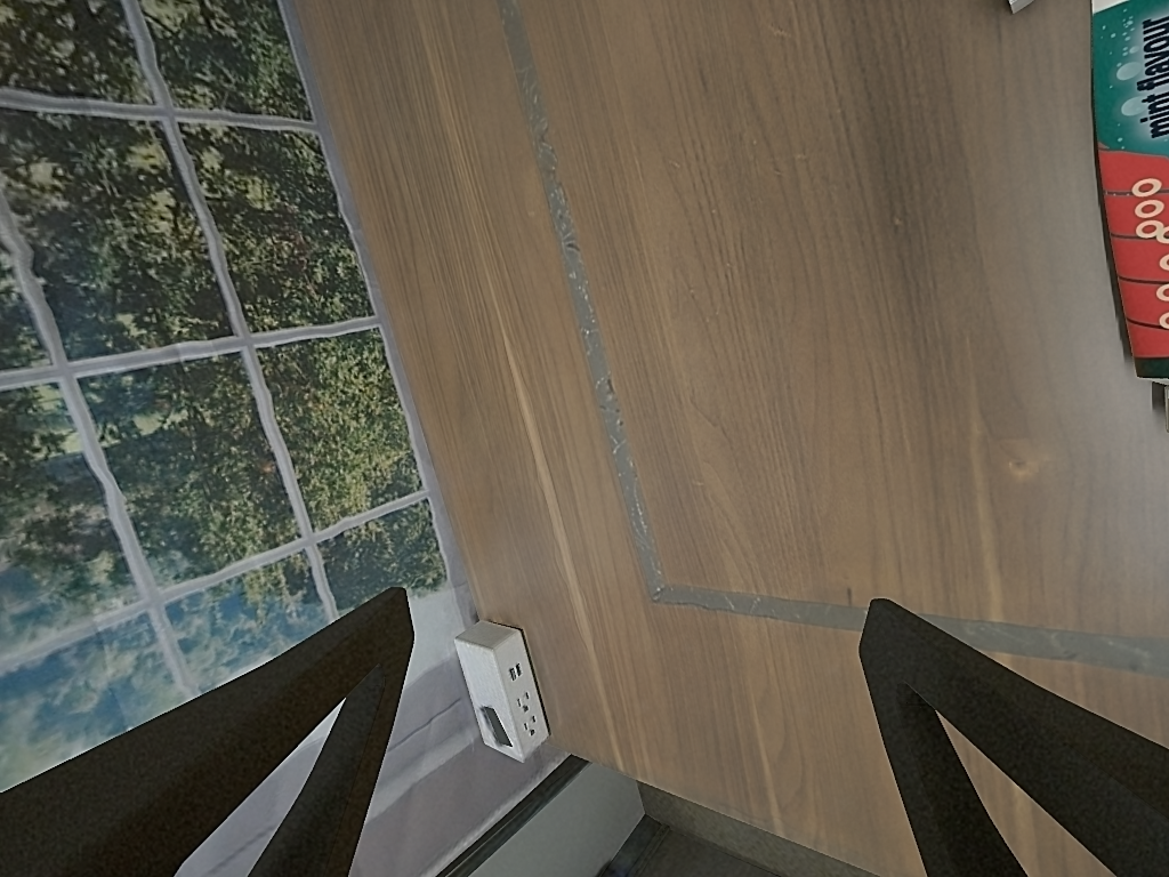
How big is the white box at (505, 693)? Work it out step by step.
Real span ~ 15.5 cm
Edges: (484, 621), (525, 761)
Span in pixels = sqrt((525 - 484)**2 + (761 - 621)**2) = 146 px
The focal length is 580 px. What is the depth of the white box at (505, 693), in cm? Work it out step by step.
Distance = focal length * real span / span in pixels = 580 * 15.5 / 146 = 61.6 cm
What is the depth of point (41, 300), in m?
0.44
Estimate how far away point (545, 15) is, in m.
0.41
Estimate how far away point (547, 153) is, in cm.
44.1
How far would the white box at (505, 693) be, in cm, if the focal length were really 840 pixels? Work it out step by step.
Distance = focal length * real span / span in pixels = 840 * 15.5 / 146 = 89.2 cm
